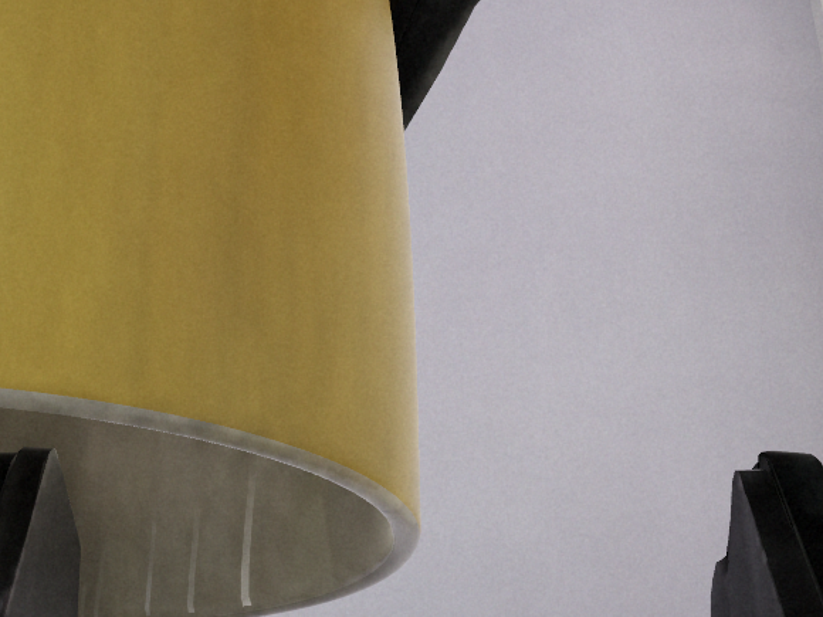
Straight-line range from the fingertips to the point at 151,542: 0.043 m.
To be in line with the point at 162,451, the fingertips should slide 0.029 m to the left.
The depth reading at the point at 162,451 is 0.148 m.
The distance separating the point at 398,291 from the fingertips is 0.026 m.
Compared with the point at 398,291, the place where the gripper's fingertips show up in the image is lower.
